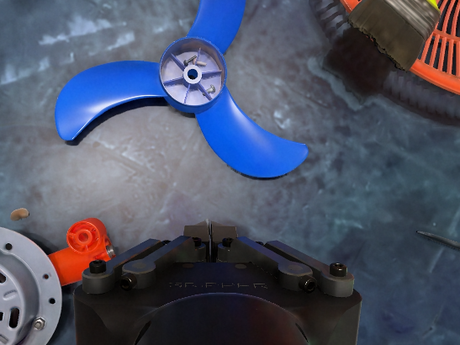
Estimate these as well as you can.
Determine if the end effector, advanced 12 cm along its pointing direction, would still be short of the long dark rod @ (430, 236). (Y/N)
N.
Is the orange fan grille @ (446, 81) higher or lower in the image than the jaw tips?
Higher.
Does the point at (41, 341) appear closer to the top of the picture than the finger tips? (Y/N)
N.
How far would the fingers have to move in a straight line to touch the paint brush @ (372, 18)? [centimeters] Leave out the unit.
16.6
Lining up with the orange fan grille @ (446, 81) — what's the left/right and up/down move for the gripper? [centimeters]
right: 16.4, then up: 9.1
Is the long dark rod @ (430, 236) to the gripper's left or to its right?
right
